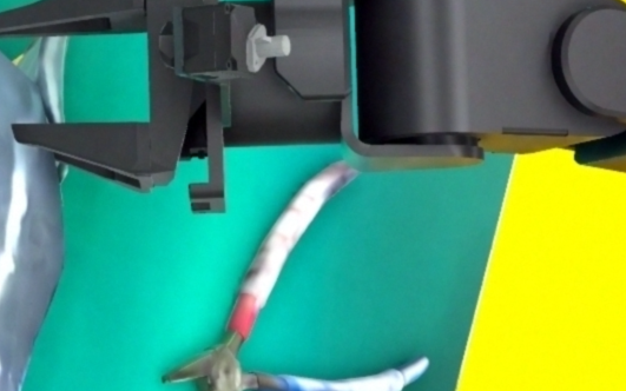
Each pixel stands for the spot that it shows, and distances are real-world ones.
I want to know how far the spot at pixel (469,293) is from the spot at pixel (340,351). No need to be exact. 0.1 m.
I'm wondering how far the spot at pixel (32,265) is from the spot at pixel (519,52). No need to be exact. 0.2 m.
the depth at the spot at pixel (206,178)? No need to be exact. 2.2 m.
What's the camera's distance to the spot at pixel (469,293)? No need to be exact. 2.3 m.
